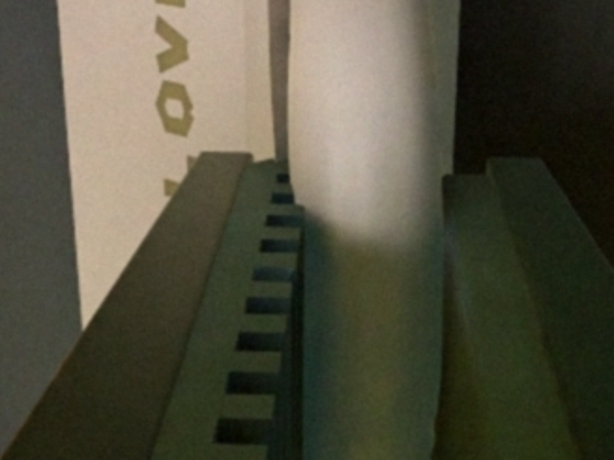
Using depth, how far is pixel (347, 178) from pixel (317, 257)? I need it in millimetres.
6 mm
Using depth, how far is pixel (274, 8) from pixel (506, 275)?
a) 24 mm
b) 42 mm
a)
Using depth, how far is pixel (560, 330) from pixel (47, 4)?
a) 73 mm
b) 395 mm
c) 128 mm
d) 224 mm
c)
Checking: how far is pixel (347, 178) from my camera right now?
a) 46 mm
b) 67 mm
b)
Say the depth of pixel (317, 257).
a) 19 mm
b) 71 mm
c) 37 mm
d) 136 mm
b)
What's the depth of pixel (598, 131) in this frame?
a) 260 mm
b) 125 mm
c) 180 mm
b)
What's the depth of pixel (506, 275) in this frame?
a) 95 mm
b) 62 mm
b)
